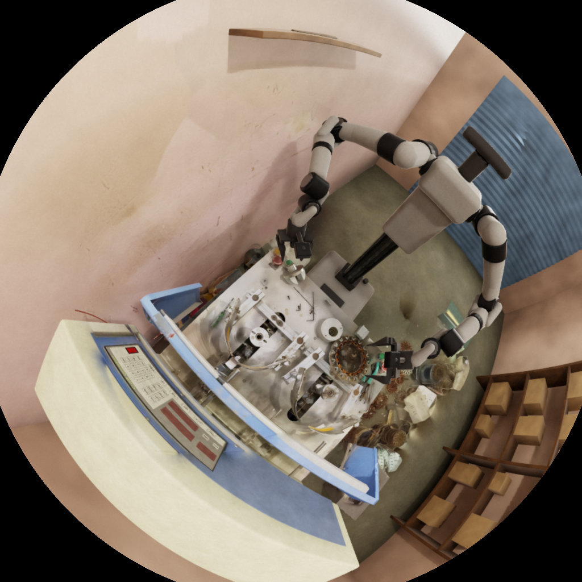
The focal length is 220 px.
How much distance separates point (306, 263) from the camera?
1623mm

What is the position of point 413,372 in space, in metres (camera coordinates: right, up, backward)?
(1.061, -0.706, -1.568)

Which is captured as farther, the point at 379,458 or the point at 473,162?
the point at 379,458

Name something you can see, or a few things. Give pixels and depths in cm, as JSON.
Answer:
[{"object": "white metal bar", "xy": [316, 359], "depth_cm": 66.6}, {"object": "spindle post", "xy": [326, 390], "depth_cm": 58.2}, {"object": "wound copper stator ring", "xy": [348, 366], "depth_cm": 70.3}]

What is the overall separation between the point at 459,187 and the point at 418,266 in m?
1.812

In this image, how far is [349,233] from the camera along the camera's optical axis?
1.954 meters

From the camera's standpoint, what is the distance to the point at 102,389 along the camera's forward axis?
215 millimetres

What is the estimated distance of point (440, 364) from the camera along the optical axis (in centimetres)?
152.8

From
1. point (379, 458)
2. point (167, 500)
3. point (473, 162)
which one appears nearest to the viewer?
point (167, 500)

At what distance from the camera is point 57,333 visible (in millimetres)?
212

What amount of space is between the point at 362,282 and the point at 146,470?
160.7 centimetres

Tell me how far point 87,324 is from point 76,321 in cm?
2.8

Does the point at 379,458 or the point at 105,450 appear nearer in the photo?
the point at 105,450

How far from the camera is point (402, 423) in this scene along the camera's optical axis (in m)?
1.465

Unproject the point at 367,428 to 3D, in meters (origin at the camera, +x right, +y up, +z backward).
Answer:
(0.553, -0.998, -1.272)

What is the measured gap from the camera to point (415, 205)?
0.616 metres

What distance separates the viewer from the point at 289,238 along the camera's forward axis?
62.0 cm

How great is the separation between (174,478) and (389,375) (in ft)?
1.800
